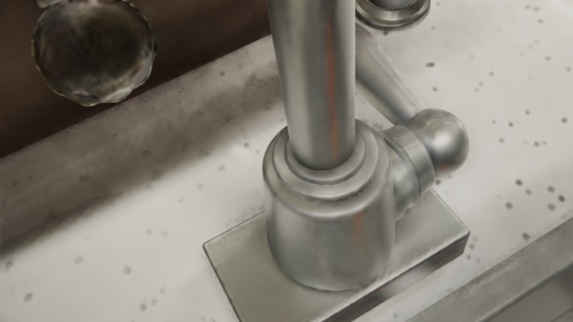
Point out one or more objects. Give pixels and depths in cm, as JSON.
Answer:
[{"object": "tap spout", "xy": [313, 37], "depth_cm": 9.9}, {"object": "faucet", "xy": [335, 238], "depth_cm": 14.6}]

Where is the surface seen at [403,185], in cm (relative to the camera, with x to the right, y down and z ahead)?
(3.8, 0.8, 16.1)

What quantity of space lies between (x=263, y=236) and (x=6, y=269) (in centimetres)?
11.7

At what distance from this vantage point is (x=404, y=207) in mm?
165

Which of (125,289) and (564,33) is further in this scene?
(564,33)

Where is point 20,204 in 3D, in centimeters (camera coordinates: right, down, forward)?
(-12.6, 2.1, 23.7)

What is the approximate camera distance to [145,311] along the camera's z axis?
0.20m

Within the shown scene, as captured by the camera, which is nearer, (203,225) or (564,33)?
(203,225)

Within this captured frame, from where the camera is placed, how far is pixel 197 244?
0.21m

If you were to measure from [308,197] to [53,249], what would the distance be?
0.14m

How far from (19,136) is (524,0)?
0.28 meters

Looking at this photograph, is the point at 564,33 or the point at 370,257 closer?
the point at 370,257

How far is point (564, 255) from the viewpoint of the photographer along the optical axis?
0.626ft

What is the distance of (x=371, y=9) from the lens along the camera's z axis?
0.28 meters

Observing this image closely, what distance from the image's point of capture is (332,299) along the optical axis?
17.6cm

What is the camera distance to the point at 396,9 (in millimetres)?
274

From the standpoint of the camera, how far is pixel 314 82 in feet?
0.36

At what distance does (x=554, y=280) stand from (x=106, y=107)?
0.23 meters
